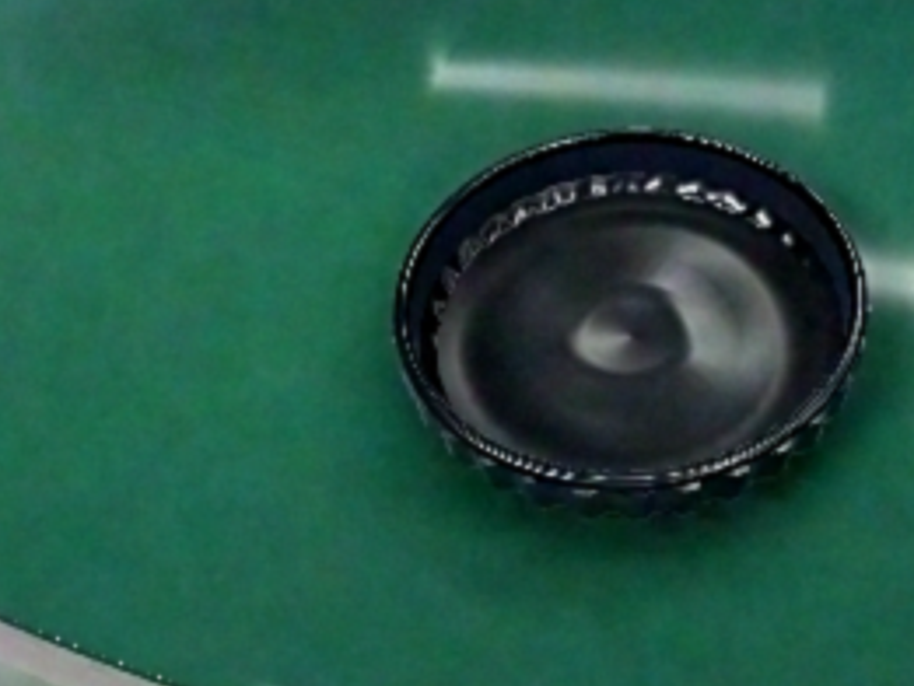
the round black cover at (737, 316) measured width: 0.053 m
depth reading for the round black cover at (737, 316): 0.122 m
